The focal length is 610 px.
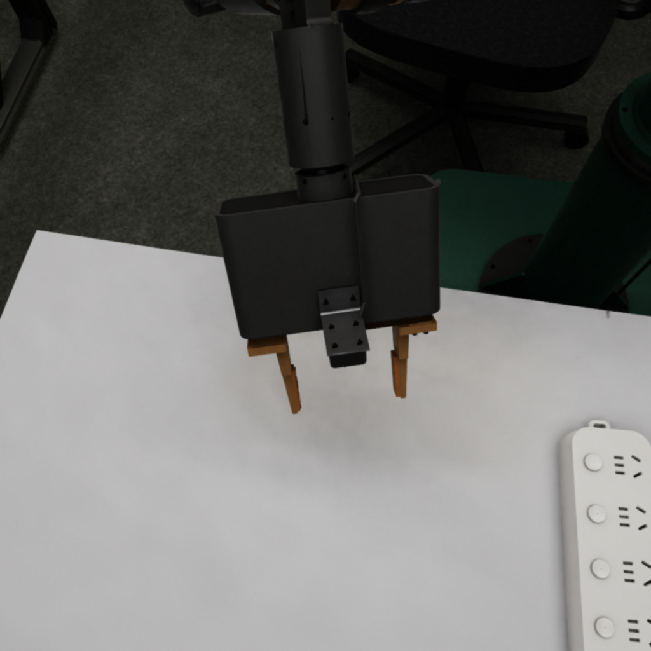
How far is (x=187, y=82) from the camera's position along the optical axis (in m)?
1.61

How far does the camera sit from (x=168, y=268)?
2.081ft

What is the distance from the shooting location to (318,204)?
37.6 cm

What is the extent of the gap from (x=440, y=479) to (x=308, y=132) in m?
0.33

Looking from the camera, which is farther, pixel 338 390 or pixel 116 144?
pixel 116 144

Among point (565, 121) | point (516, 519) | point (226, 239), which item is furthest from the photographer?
point (565, 121)

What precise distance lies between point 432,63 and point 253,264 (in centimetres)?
78.5

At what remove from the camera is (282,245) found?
1.266 feet

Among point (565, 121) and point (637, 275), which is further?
point (565, 121)

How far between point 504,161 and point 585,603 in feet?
3.94

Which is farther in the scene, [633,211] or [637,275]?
[637,275]

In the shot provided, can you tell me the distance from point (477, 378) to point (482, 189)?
2.157 ft

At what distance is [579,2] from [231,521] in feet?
3.27

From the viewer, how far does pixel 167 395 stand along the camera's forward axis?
22.92 inches

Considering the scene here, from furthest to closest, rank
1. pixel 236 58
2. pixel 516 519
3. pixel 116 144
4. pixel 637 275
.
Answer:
pixel 236 58
pixel 116 144
pixel 637 275
pixel 516 519

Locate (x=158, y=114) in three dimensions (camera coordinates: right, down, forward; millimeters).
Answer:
(-428, -540, 1566)

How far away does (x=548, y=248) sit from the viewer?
874 millimetres

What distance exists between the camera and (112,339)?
1.987ft

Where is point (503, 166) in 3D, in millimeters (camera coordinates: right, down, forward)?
(429, -385, 1475)

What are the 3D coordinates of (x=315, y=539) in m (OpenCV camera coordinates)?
(-0.009, 0.185, 0.528)

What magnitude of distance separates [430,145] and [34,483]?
123.4 cm

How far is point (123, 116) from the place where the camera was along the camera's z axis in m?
1.57

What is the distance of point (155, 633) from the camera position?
50.3cm
